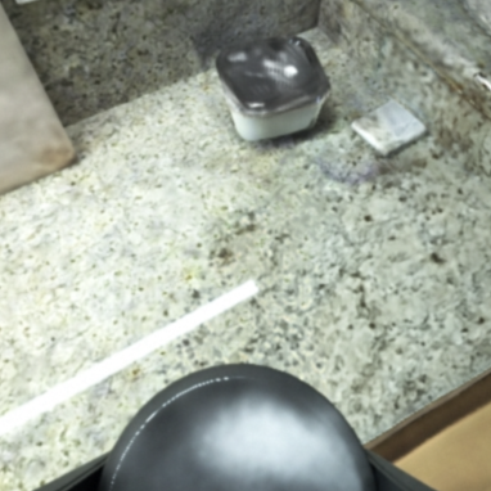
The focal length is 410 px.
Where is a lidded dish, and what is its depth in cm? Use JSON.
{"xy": [288, 94], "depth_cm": 51.9}
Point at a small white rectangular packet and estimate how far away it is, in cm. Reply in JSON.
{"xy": [387, 134], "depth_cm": 55.8}
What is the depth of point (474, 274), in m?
0.47
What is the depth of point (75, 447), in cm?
39.2
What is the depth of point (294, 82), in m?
0.53
